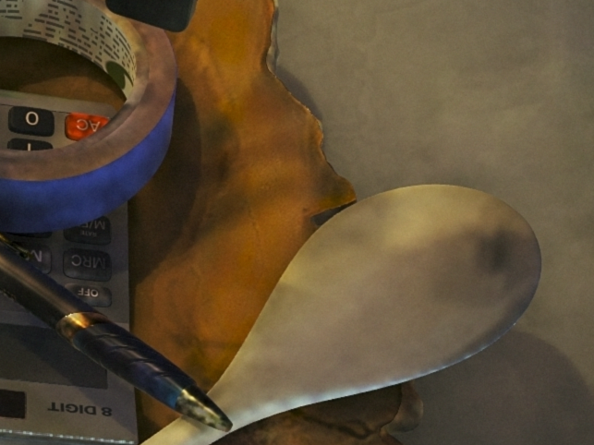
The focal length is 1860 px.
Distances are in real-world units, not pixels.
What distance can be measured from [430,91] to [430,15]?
3.7 cm

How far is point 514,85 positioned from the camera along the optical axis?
654 millimetres

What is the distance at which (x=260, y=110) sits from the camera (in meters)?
0.57

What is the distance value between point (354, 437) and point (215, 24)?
161 millimetres

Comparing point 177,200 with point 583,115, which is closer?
point 177,200

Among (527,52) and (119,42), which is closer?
(119,42)

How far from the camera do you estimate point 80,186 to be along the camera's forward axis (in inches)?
21.12

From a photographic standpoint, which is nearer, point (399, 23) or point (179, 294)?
point (179, 294)

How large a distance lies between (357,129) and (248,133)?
6.7 centimetres

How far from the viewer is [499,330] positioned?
1.712 feet

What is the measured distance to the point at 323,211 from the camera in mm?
550

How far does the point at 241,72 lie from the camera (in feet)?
1.91

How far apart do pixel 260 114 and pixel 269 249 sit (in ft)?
0.16

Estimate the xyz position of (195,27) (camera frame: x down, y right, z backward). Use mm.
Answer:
(-63, -33, -603)

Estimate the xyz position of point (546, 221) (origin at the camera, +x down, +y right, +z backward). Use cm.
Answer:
(0.0, 8.2, -61.9)

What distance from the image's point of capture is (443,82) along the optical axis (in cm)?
65.0

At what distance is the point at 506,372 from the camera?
1.905ft
